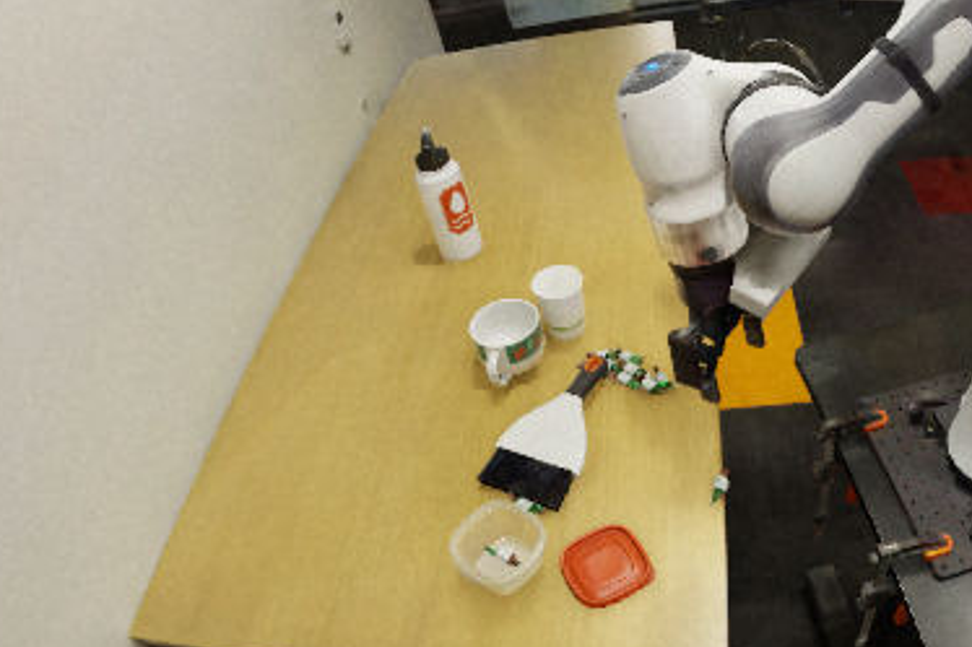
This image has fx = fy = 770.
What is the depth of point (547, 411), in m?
1.183
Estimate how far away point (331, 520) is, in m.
1.182
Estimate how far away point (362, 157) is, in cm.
208.8
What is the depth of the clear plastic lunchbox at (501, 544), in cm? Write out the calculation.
True span ≈ 12.3 cm
Edge pixels: (467, 579), (532, 514)
Span in pixels = √((532 - 467)² + (579 - 514)²) = 92 px
Depth = focal length · true span / span in pixels = 770 · 12.3 / 92 = 102.9 cm
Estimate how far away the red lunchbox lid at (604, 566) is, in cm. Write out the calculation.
True span ≈ 11.5 cm
Edge pixels: (567, 585), (644, 547)
Span in pixels = √((644 - 567)² + (585 - 547)²) = 86 px
Depth = focal length · true span / span in pixels = 770 · 11.5 / 86 = 103.0 cm
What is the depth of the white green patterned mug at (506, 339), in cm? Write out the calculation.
True span ≈ 11.2 cm
Edge pixels: (478, 354), (540, 323)
Span in pixels = √((540 - 478)² + (354 - 323)²) = 69 px
Depth = focal length · true span / span in pixels = 770 · 11.2 / 69 = 125.0 cm
